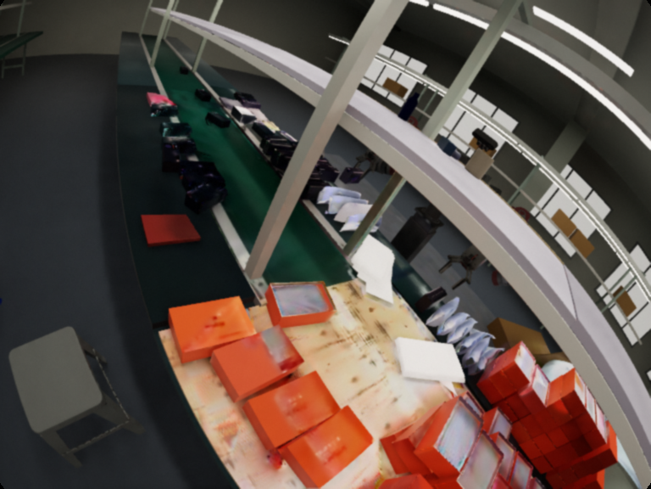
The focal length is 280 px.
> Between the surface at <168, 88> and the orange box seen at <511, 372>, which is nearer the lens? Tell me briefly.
It's the orange box seen at <511, 372>.
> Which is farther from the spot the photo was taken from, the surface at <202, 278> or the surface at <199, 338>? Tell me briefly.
the surface at <202, 278>
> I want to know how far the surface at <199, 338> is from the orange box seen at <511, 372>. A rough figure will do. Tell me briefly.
About 99 centimeters apart.
